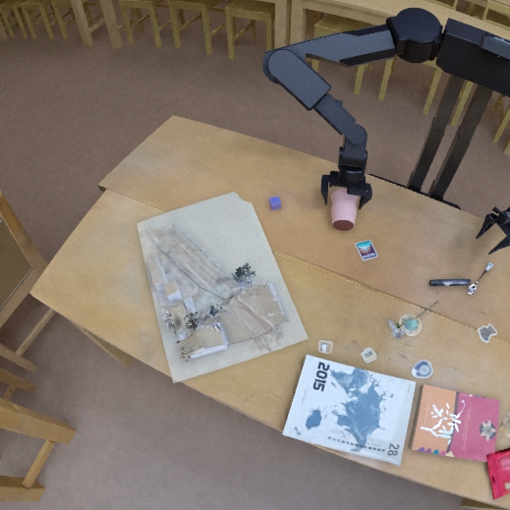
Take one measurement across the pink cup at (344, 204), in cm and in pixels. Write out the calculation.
Physical size ≈ 12.3 cm
Endpoints: (344, 188), (344, 230)
Size in pixels = 230 - 188 = 42 px
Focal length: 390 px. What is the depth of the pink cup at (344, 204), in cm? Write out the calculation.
Depth = focal length · physical size / size in pixels = 390 · 12.3 / 42 = 114.2 cm
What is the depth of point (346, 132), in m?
0.949
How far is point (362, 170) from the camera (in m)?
1.007
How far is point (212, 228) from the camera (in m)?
1.127
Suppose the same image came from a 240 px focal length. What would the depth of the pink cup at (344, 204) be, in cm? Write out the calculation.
Depth = focal length · physical size / size in pixels = 240 · 12.3 / 42 = 70.3 cm
